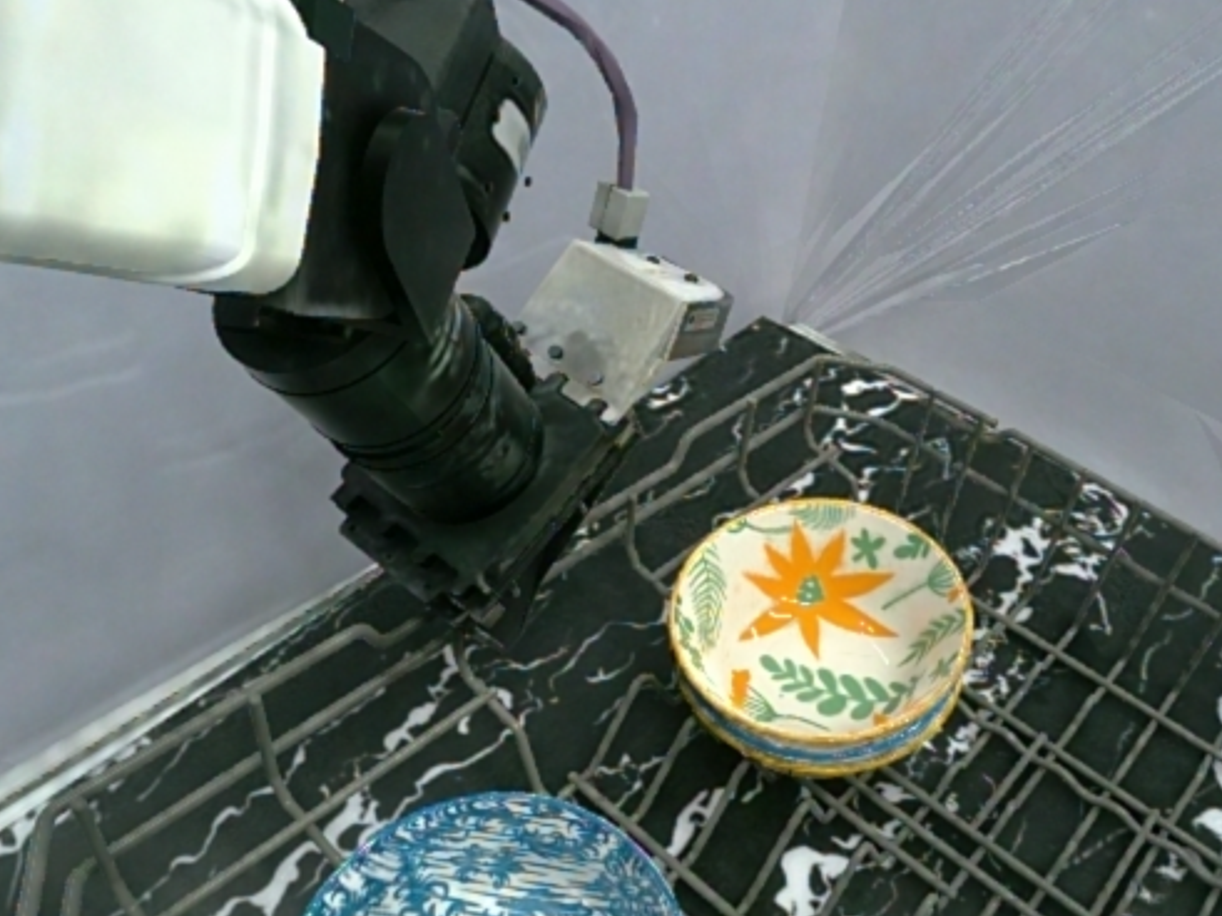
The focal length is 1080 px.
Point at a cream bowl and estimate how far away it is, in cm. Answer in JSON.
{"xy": [867, 606], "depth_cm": 48.7}
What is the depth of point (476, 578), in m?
0.361
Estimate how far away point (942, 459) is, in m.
0.578
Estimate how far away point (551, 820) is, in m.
0.358
